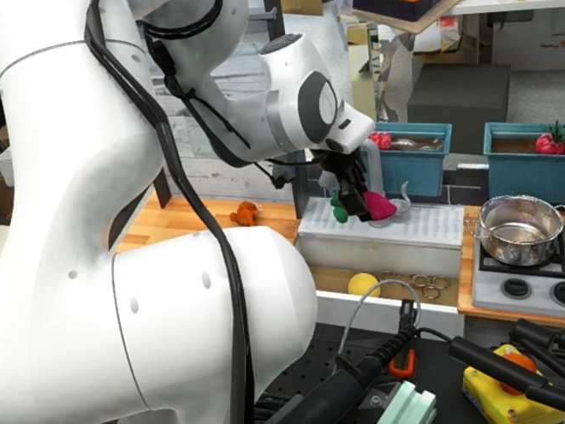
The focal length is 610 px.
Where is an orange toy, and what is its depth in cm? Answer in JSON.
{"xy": [247, 212], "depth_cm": 131.2}
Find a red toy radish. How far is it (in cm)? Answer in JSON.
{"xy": [550, 144], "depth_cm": 108.9}
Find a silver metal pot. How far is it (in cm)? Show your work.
Location: (511, 223)
Edges: (496, 197), (551, 255)
Size in pixels = √((551 − 496)² + (255 − 197)²) = 80 px
Actual size ≈ 13.3 cm
Depth = focal length × actual size ÷ size in pixels = 610 × 13.3 ÷ 80 = 101.4 cm
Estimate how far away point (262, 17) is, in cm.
107.6
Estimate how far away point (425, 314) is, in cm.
108.2
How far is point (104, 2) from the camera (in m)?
0.425
